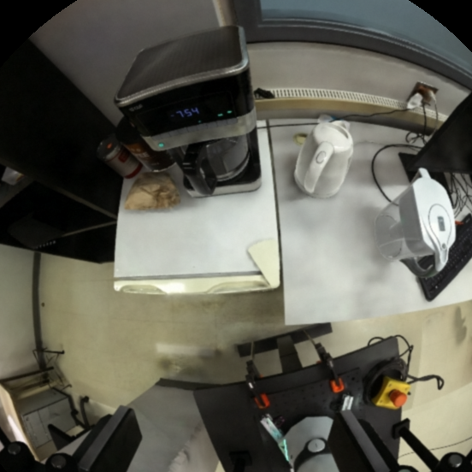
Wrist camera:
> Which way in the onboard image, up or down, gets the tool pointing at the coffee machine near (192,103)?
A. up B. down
A. up
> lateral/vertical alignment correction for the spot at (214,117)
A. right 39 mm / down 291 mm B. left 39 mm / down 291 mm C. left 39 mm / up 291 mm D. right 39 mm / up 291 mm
C. left 39 mm / up 291 mm
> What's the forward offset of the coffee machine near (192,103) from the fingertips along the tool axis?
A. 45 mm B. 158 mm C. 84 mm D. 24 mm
B. 158 mm
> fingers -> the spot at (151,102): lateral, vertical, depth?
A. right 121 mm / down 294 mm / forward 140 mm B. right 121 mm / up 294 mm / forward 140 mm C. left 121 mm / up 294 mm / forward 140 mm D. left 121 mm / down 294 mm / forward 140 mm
C. left 121 mm / up 294 mm / forward 140 mm
